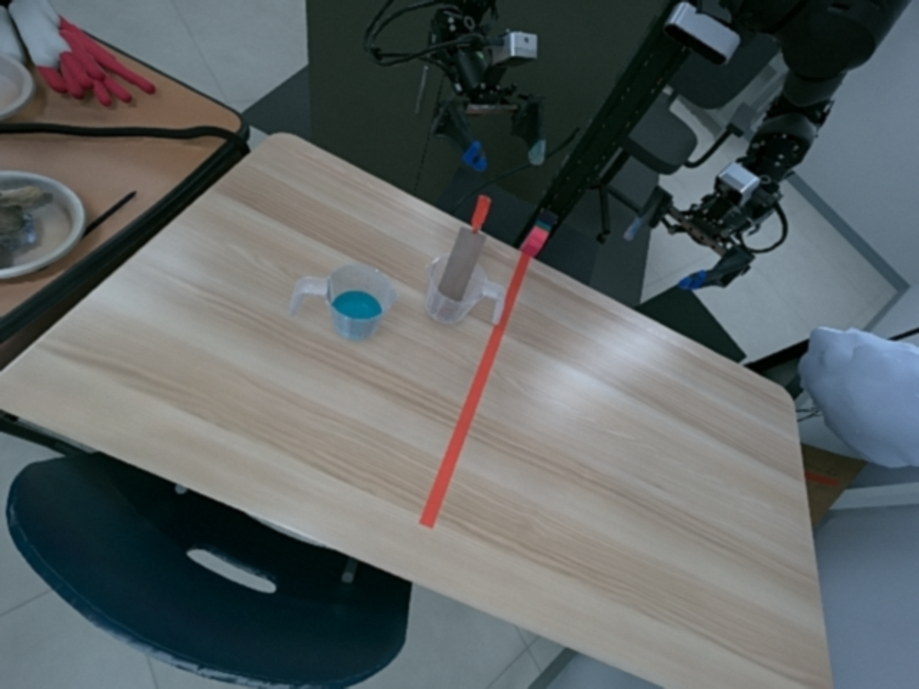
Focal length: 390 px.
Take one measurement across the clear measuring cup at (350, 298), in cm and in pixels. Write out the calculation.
Physical span ~ 12.5 cm
Opposite edges: (300, 279), (386, 313)
Span in pixels = sqrt((386 - 300)**2 + (313 - 279)**2) = 92 px
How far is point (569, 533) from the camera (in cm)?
56.4
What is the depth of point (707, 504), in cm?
65.5
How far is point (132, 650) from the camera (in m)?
0.905
